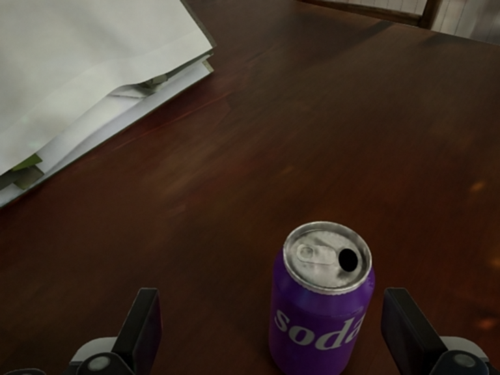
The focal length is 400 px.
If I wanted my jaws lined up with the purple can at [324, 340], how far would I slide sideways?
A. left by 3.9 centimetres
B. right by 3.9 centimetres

B

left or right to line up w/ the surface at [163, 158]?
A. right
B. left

B

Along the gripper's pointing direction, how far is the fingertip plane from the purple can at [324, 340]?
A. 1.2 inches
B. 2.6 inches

B

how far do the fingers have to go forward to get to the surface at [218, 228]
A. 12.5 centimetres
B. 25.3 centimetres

B

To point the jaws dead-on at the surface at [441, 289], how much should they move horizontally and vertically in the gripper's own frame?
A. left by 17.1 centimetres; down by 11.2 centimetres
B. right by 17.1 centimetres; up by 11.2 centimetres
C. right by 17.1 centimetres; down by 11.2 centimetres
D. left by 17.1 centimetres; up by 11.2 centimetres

C

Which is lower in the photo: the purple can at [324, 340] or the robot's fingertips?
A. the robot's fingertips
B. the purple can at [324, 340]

B

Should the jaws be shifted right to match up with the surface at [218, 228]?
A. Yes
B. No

B

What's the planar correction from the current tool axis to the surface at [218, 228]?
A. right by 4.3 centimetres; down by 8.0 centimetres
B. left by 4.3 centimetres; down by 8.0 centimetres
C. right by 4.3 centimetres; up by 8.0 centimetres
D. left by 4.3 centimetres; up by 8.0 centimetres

B

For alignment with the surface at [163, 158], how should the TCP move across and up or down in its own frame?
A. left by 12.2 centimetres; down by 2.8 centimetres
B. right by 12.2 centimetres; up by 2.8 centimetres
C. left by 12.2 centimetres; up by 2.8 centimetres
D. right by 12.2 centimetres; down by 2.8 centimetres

A

